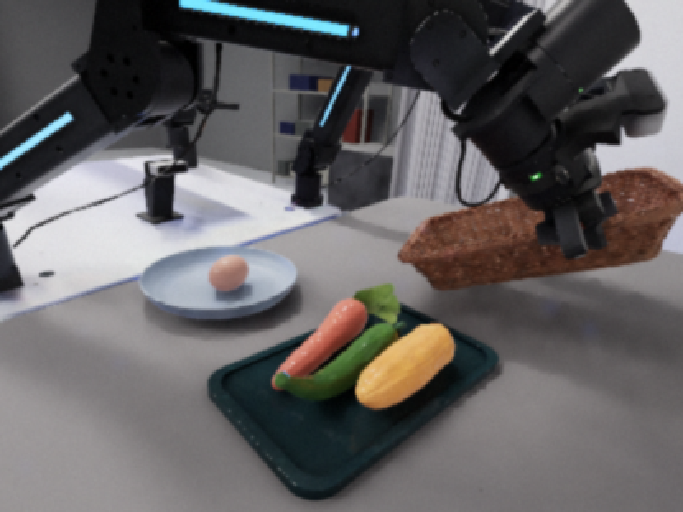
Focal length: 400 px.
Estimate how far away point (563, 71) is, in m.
0.266
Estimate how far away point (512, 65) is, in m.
0.296
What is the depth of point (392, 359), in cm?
32.9
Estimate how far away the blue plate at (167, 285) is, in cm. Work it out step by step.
Actual size ≈ 19.4 cm
Edge pixels: (138, 282), (294, 282)
Size in pixels = 294 − 138 = 156 px
Distance = focal length × actual size / size in pixels = 400 × 19.4 / 156 = 49.7 cm
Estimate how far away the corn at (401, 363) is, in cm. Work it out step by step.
Actual size ≈ 4.3 cm
Edge pixels: (388, 347), (421, 387)
Size in pixels = √((421 − 388)² + (387 − 347)²) = 52 px
Distance = focal length × actual size / size in pixels = 400 × 4.3 / 52 = 33.1 cm
